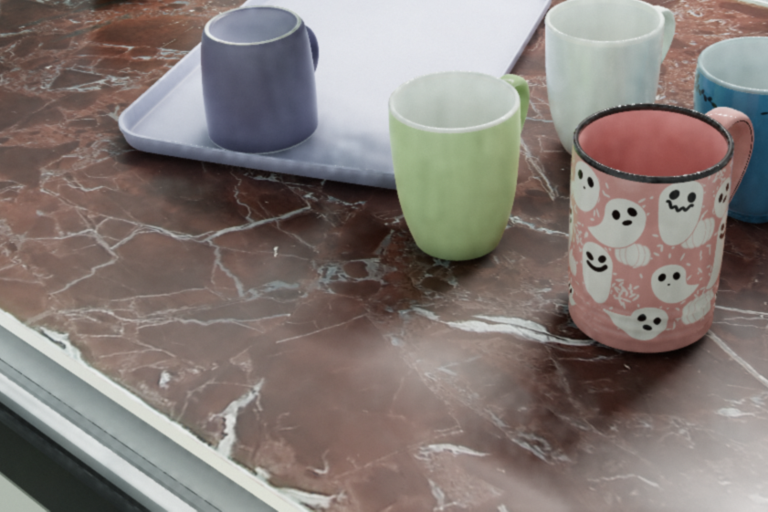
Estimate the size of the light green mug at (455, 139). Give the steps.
Actual span ≈ 12.3 cm
Endpoints: (447, 259), (461, 70)
Span in pixels = sqrt((461 - 447)^2 + (259 - 70)^2) = 190 px
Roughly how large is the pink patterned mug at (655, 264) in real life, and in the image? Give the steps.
Actual span ≈ 14.3 cm
Endpoints: (651, 353), (665, 104)
Span in pixels = sqrt((665 - 651)^2 + (353 - 104)^2) = 249 px
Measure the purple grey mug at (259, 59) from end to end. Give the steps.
Actual span ≈ 11.6 cm
Endpoints: (259, 5), (259, 154)
Span in pixels = 154 - 5 = 149 px
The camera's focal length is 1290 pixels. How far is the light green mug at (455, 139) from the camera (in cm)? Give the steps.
Distance from the camera = focal length * actual span / span in pixels = 1290 * 12.3 / 190 = 83.5 cm
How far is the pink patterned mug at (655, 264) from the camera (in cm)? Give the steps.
Distance from the camera = focal length * actual span / span in pixels = 1290 * 14.3 / 249 = 74.1 cm
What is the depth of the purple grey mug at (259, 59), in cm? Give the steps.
Distance from the camera = focal length * actual span / span in pixels = 1290 * 11.6 / 149 = 100.4 cm
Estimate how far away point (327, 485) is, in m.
0.66
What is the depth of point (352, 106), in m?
1.02
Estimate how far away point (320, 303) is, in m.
0.80
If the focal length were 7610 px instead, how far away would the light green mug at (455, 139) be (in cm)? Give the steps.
Distance from the camera = focal length * actual span / span in pixels = 7610 * 12.3 / 190 = 492.6 cm
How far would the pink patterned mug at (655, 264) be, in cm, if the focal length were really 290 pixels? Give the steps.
Distance from the camera = focal length * actual span / span in pixels = 290 * 14.3 / 249 = 16.7 cm
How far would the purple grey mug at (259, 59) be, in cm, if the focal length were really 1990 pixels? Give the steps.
Distance from the camera = focal length * actual span / span in pixels = 1990 * 11.6 / 149 = 154.9 cm
